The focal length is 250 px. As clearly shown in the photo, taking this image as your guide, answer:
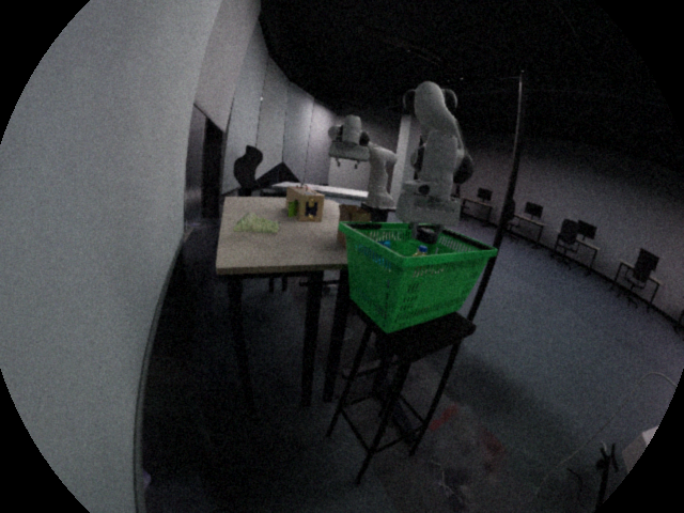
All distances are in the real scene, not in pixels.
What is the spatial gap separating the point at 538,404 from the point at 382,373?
3.596 feet

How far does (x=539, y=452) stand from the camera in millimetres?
698

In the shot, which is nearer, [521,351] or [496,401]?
[496,401]

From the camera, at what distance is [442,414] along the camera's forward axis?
103.3cm

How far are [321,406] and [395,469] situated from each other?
1.545 feet

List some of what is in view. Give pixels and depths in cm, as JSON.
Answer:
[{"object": "wooden latch toy box", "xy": [301, 205], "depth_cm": 113.6}, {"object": "light green cloth", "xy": [250, 223], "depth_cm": 91.6}, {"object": "green basket", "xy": [463, 268], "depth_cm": 59.7}, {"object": "black stool", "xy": [431, 337], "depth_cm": 58.0}]

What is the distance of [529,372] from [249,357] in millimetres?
1901

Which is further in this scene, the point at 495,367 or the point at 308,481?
the point at 495,367

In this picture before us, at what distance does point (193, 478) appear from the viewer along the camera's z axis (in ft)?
1.218

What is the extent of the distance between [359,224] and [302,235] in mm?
342

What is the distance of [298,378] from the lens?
47.01 inches

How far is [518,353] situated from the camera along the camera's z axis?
1501 mm

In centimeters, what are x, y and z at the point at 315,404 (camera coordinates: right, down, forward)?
(-12.7, 71.9, 105.3)

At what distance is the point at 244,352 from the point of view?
78.0 cm

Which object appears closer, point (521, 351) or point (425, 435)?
point (425, 435)

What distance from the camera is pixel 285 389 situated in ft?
3.645

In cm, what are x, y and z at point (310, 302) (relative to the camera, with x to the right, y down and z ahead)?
(-10.4, 15.3, 80.2)

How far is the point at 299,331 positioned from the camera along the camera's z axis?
5.148ft
